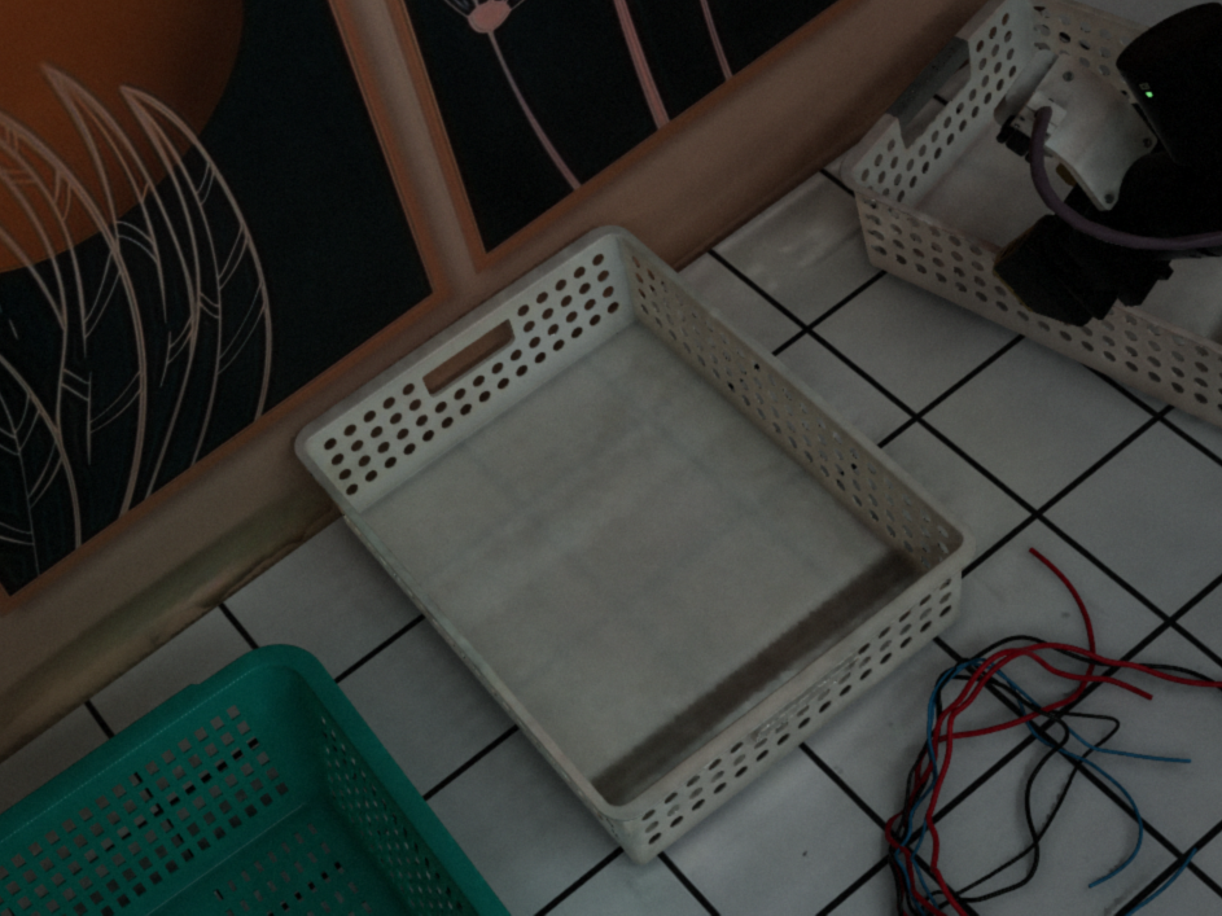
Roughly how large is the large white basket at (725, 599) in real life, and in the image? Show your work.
True span ~ 25.9 cm
Opposite edges: (465, 663), (800, 379)
Apparent span = sqrt((800 - 465)**2 + (663 - 379)**2) = 439 px
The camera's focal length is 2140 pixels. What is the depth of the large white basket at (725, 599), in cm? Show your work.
Depth = focal length * true span / apparent span = 2140 * 25.9 / 439 = 126.3 cm
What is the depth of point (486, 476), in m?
1.349
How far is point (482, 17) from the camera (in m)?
1.213
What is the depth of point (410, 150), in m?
1.235
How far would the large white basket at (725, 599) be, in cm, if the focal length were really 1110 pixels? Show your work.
Depth = focal length * true span / apparent span = 1110 * 25.9 / 439 = 65.5 cm
